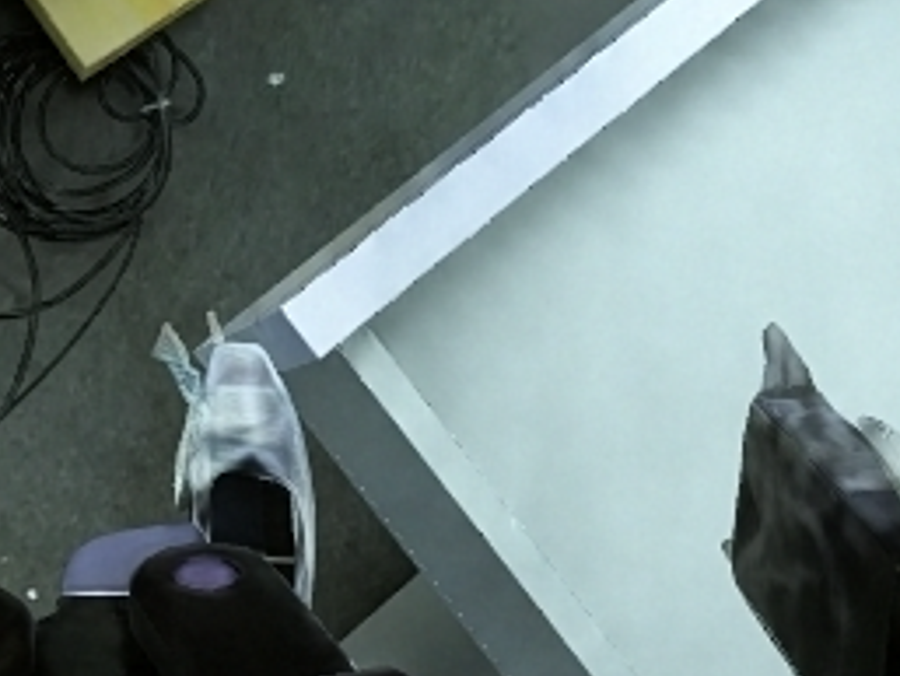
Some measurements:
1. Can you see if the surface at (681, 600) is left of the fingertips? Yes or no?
No
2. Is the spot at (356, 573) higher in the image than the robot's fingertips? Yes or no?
No
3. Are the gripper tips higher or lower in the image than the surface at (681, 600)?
Higher
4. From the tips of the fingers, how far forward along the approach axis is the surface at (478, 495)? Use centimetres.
24.4cm
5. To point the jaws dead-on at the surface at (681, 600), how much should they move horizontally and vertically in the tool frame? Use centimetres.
Right by 12.6cm, then down by 20.6cm
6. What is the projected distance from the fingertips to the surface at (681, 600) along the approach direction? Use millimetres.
318mm
